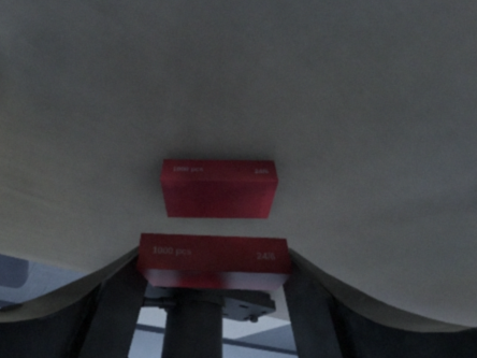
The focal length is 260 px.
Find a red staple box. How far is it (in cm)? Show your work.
Position in the image: (206, 271)
Edge pixels: (137, 259), (290, 264)
Span in pixels = √((290 - 137)² + (264 - 259)²) = 153 px
True span ≈ 7.0 cm
Depth = focal length × true span / span in pixels = 260 × 7.0 / 153 = 11.9 cm
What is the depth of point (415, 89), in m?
0.129
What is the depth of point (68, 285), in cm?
8.7
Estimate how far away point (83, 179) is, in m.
0.177
